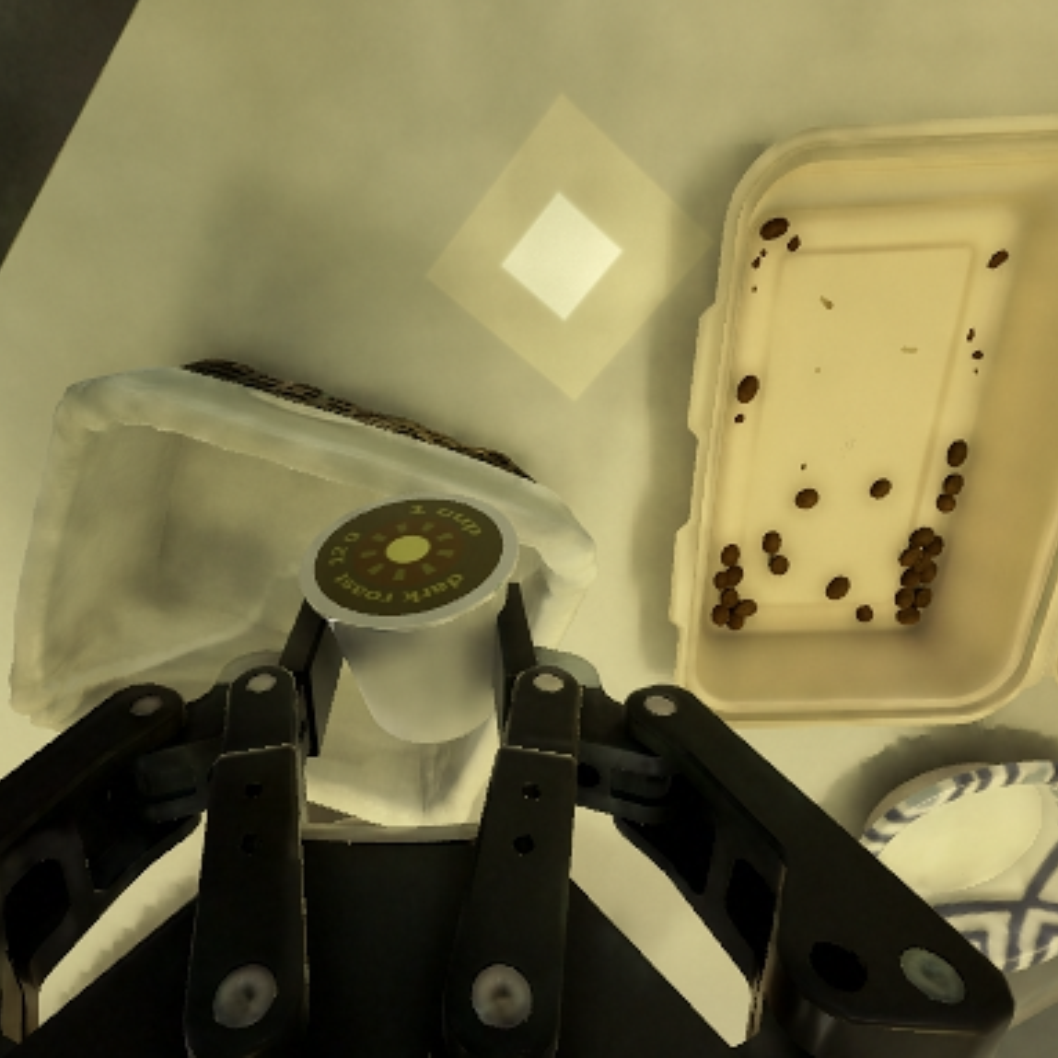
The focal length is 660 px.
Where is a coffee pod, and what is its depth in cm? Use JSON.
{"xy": [415, 573], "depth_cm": 14.2}
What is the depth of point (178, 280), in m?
0.274
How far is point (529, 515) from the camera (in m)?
0.219
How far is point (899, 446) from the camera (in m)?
0.295
